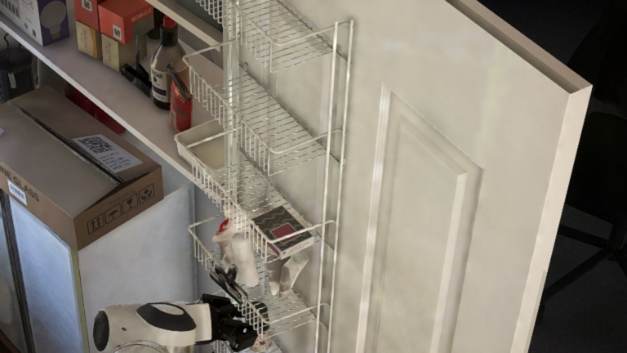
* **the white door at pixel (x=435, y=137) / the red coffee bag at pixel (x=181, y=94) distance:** 1.00 m.
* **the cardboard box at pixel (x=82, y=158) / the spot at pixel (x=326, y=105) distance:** 1.26 m.
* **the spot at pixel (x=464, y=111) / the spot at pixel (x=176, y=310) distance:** 0.70 m.
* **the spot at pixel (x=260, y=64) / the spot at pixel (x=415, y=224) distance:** 0.43 m.
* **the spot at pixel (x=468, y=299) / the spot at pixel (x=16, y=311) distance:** 2.10 m.
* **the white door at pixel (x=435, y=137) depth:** 1.59 m.
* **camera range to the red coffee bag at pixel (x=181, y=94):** 2.48 m.
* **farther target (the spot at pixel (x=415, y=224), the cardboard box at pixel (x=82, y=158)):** The cardboard box at pixel (x=82, y=158).
